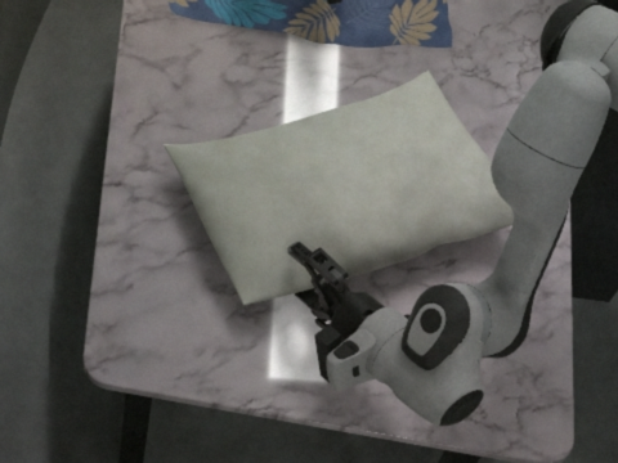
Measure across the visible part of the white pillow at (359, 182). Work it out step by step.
Actual span ≈ 42.1 cm
Edges: (203, 226), (481, 148)
Span in the image = √((481 - 203)² + (226 - 148)²) = 289 px
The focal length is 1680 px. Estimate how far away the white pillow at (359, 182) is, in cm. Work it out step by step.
Distance = focal length × actual span / span in the image = 1680 × 42.1 / 289 = 244.7 cm
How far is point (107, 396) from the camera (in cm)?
304.1
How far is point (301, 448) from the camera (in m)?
3.067
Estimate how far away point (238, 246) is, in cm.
231.6
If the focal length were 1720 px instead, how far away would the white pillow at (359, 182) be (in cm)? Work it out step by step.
Distance = focal length × actual span / span in the image = 1720 × 42.1 / 289 = 250.6 cm
